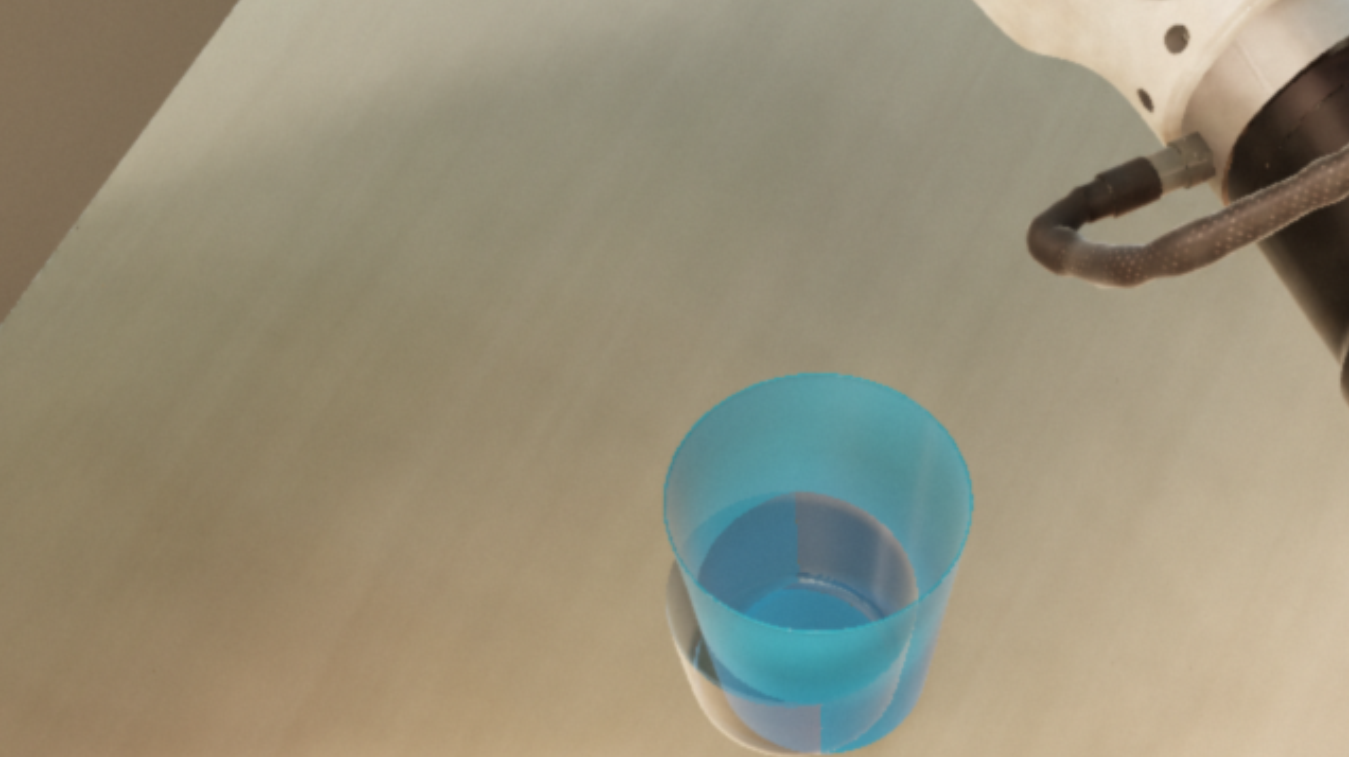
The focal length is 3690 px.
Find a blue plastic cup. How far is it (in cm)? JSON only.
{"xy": [794, 652], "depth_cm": 91.3}
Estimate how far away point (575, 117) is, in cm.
111.5
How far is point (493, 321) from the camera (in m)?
1.070
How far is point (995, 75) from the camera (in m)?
1.113
